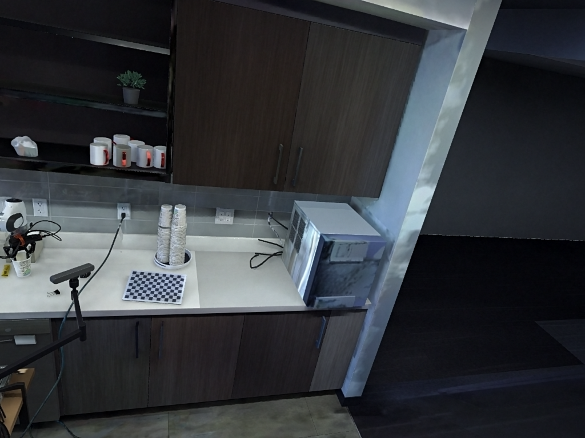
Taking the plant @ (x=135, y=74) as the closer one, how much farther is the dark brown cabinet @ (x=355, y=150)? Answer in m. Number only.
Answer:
0.35
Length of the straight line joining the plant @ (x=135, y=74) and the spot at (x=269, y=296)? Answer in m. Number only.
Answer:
1.37
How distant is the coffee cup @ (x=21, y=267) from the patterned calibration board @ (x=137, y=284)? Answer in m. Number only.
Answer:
0.58
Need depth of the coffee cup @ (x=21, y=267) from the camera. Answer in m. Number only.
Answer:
2.04
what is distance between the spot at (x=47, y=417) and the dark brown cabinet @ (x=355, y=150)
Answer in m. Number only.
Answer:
2.25
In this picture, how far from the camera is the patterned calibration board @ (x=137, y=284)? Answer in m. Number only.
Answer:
2.13
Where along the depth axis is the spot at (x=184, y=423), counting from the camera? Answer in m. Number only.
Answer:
2.43
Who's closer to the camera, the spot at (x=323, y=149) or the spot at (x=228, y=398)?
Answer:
spot at (x=323, y=149)
